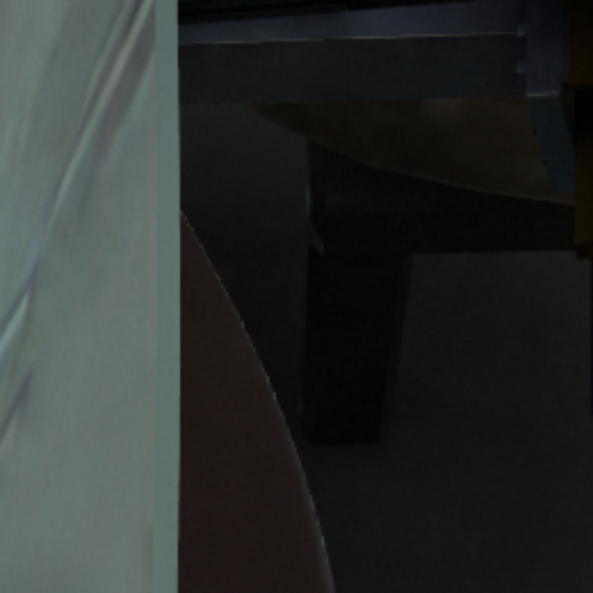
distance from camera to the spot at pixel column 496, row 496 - 1.24 metres
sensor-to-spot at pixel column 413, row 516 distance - 1.23 metres
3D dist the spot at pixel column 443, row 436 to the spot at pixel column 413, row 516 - 0.05 metres
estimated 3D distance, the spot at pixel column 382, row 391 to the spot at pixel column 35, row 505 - 0.78 metres
